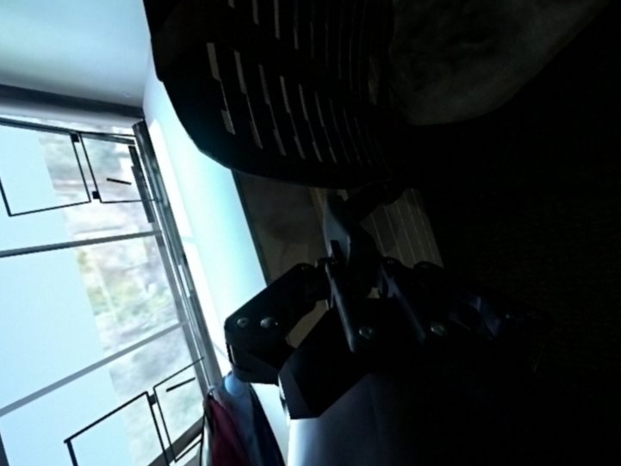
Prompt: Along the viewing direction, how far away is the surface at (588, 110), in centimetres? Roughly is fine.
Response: About 27 centimetres.

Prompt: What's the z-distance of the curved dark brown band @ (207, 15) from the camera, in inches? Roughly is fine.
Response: It's about 7 inches away.

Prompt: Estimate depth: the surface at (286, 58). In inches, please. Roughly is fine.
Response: The surface at (286, 58) sits about 9 inches away.

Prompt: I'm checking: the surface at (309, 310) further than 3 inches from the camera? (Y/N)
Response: Y

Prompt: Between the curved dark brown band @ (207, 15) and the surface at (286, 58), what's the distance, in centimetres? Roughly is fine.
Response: Roughly 8 centimetres.

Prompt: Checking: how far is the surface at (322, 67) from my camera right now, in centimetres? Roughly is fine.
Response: Estimated at 27 centimetres.

